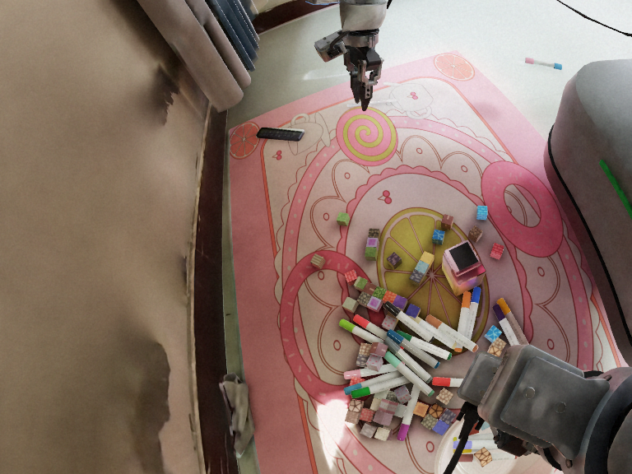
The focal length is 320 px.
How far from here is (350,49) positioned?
0.493m

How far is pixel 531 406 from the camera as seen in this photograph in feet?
0.344

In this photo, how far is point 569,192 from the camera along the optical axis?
17.22 inches

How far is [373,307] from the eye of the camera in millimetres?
537

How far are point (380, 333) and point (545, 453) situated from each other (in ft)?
1.290

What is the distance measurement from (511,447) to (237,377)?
493mm

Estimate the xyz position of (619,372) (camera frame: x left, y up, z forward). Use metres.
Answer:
(-0.156, -0.070, 0.100)

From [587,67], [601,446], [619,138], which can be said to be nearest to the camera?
[601,446]

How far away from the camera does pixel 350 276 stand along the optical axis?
57.8cm

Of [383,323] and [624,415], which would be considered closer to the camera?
[624,415]

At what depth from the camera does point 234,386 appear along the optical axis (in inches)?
21.10

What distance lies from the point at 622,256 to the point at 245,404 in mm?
677

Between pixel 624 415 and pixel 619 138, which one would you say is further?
pixel 619 138

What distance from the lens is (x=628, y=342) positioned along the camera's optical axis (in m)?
0.300

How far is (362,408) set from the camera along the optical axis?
0.475 m

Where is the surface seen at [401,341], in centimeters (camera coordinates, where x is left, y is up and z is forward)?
(-13.9, -17.1, 48.9)

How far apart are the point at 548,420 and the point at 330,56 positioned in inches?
19.97

